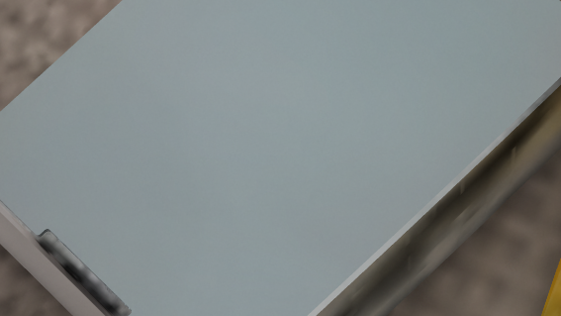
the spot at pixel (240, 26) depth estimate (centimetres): 61
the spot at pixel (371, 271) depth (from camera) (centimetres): 59
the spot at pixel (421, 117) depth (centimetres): 60
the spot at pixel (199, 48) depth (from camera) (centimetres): 61
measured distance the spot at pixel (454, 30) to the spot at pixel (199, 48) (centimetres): 6
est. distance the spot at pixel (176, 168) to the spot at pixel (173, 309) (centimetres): 4
